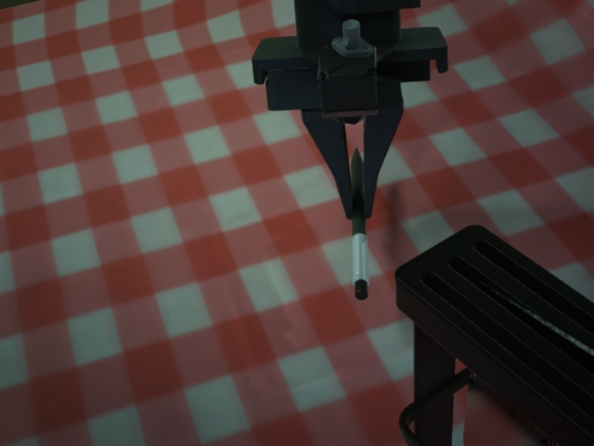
Input: Distance of the point at <115, 183> from the lens?
Output: approximately 612 millimetres
Input: Distance from camera: which is greater, the point at <98, 123> or the point at <416, 285>?
Output: the point at <98, 123>
Input: For this image, is the camera closer to the point at <84, 166> or not, when compared with the point at <376, 172>? Yes or no?
Output: no
Input: what is distance of the point at <373, 137> to the camera
Output: approximately 485 millimetres
Input: Depth estimate for the point at <225, 148>, please.
Output: approximately 631 millimetres
